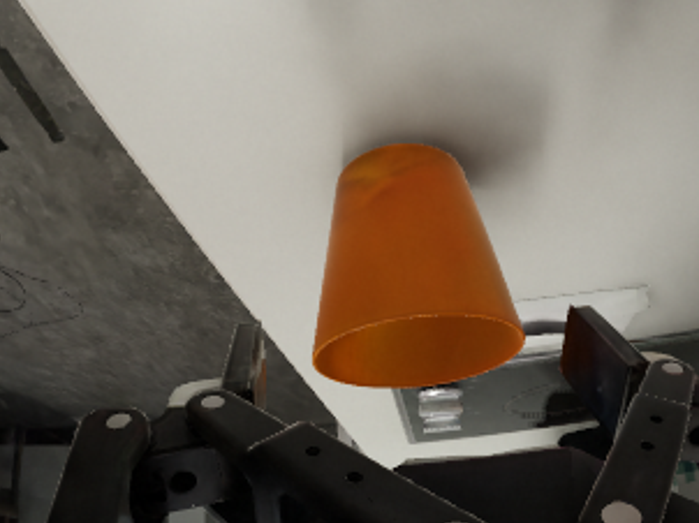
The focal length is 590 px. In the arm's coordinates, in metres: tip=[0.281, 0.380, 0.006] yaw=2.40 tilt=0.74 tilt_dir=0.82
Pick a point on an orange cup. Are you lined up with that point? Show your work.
Orange cup: at (403, 306)
Spot straight below the gripper: (386, 107)
Error right in the picture ~ 0.000 m
Error up in the picture ~ -0.008 m
Picture right, in the arm's axes = (cos(yaw), sin(yaw)) = (cos(2.40), sin(2.40)) = (-0.737, 0.675)
Picture up, in the arm's axes = (-sin(yaw), cos(yaw)) = (-0.675, -0.737)
Move = error right * picture right + error up * picture up = 0.000 * (-0.737, 0.675) + (-0.008) * (-0.675, -0.737) = (0.005, 0.006) m
New position = tip + move = (0.281, 0.380) + (0.005, 0.006) = (0.286, 0.386) m
Length of the move = sqrt(0.005**2 + 0.006**2) = 0.008 m
Lined up (within 0.02 m)? 0.008 < 0.02, so yes
